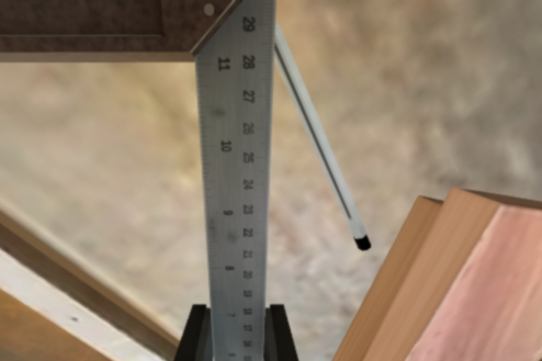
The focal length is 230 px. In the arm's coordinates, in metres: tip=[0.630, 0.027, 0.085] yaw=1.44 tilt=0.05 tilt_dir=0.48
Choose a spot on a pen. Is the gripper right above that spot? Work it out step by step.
Pen: pixel (316, 139)
Spot straight below the gripper: (238, 271)
Gap right in the picture ~ 0.041 m
Gap up in the picture ~ 0.087 m
Picture right, in the arm's axes = (cos(yaw), sin(yaw)) = (cos(1.44), sin(1.44)) = (0.130, 0.991)
Picture up, in the arm's axes = (-sin(yaw), cos(yaw)) = (-0.991, 0.130)
Move = gap right * picture right + gap up * picture up = 0.041 * (0.130, 0.991) + 0.087 * (-0.991, 0.130) = (-0.081, 0.052) m
Target = tip + move = (0.630, 0.027) + (-0.081, 0.052) = (0.549, 0.079) m
Length of the move = sqrt((-0.081)**2 + 0.052**2) = 0.096 m
Lined up (within 0.02 m)? 0.096 >= 0.02, so no
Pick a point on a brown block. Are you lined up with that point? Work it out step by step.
Brown block: pixel (415, 221)
Spot straight below the gripper: (238, 271)
Gap right in the picture ~ 0.106 m
Gap up in the picture ~ 0.039 m
Picture right, in the arm's axes = (cos(yaw), sin(yaw)) = (cos(1.44), sin(1.44)) = (0.130, 0.991)
Picture up, in the arm's axes = (-sin(yaw), cos(yaw)) = (-0.991, 0.130)
Move = gap right * picture right + gap up * picture up = 0.106 * (0.130, 0.991) + 0.039 * (-0.991, 0.130) = (-0.025, 0.110) m
Target = tip + move = (0.630, 0.027) + (-0.025, 0.110) = (0.605, 0.137) m
Length of the move = sqrt((-0.025)**2 + 0.110**2) = 0.113 m
Lined up (within 0.02 m)? 0.113 >= 0.02, so no
